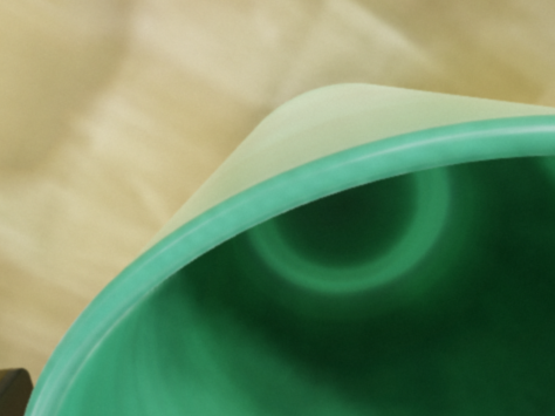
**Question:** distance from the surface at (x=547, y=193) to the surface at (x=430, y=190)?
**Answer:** approximately 0.041 meters

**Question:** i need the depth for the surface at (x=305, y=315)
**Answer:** approximately 0.114 meters

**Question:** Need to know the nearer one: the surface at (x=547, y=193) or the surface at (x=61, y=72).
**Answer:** the surface at (x=547, y=193)

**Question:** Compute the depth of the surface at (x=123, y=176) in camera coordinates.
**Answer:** approximately 0.113 meters

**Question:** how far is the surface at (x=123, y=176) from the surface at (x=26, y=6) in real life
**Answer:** approximately 0.039 meters

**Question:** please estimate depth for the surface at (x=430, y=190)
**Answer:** approximately 0.111 meters

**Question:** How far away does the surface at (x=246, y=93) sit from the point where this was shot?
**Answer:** approximately 0.106 meters

